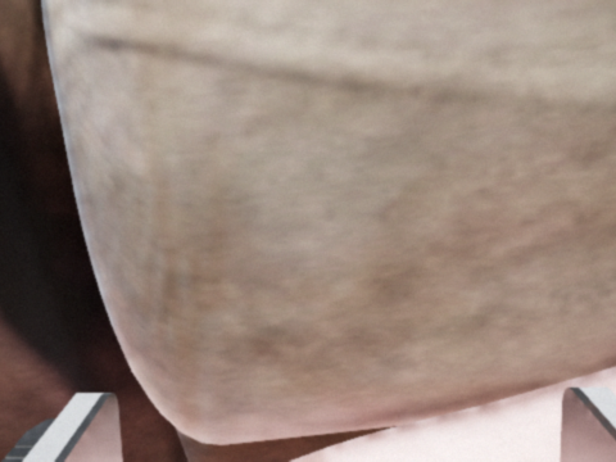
What's the z-distance of the spot at <564, 132> from the camera?
Answer: About 14.6 cm
What's the depth to the spot at <281, 316>?
Answer: About 16.6 cm
I need to know: is the spot at <356, 114> nearer the camera than the spot at <311, 447> is? Answer yes or no.
Answer: Yes
Camera distance of the spot at <64, 281>?
Answer: About 19.6 cm
